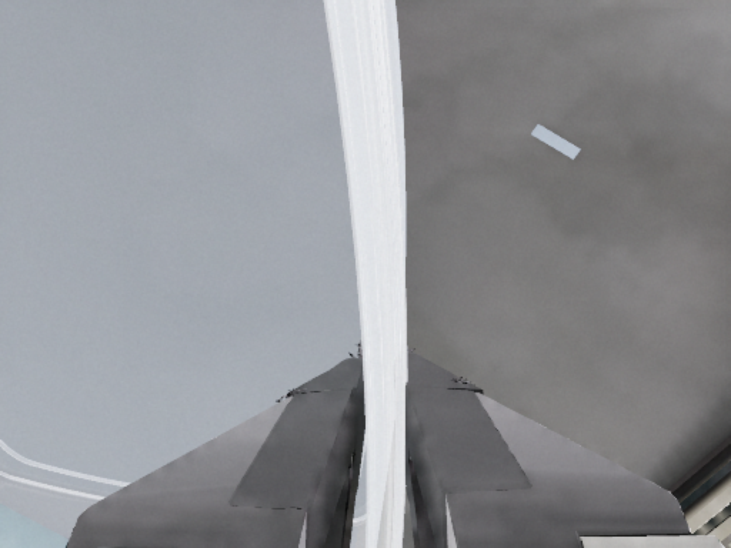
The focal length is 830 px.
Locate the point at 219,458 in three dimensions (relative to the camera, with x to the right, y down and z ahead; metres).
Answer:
(-0.018, 0.023, 0.104)

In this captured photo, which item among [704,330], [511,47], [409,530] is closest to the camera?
[511,47]

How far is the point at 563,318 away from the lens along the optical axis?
335 millimetres

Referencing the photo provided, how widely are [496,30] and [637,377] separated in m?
0.156

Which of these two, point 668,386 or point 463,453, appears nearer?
point 463,453

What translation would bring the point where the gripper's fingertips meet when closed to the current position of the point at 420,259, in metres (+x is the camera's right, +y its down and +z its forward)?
(0.019, -0.024, 0.169)

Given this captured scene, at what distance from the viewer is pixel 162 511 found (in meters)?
0.087

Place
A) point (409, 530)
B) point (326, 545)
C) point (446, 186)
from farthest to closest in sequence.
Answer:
1. point (409, 530)
2. point (446, 186)
3. point (326, 545)

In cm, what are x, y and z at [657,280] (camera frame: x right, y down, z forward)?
(11.3, 0.2, 32.3)

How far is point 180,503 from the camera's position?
0.089m

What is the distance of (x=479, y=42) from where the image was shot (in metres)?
0.285

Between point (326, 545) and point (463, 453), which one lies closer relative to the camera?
point (463, 453)

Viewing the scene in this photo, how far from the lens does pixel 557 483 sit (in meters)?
0.090

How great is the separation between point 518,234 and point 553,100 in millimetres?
53

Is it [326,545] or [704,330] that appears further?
[704,330]

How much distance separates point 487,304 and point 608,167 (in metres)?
0.072

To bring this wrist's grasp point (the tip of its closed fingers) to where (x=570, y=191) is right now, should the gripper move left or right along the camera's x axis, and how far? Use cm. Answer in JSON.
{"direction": "right", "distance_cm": 7.3}

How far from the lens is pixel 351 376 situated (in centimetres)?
14.6

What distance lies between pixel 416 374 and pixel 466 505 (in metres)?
0.056

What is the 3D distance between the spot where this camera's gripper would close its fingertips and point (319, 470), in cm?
6.1

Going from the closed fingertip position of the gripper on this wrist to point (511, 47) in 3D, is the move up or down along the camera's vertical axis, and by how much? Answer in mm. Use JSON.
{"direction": "up", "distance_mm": 96}

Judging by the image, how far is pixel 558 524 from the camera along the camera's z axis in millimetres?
83

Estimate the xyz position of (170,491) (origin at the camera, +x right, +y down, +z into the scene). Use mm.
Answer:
(-22, 24, 92)

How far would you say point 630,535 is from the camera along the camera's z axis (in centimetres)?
8.2

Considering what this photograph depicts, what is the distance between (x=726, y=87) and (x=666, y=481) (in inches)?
7.02

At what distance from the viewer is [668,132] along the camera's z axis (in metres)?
0.294
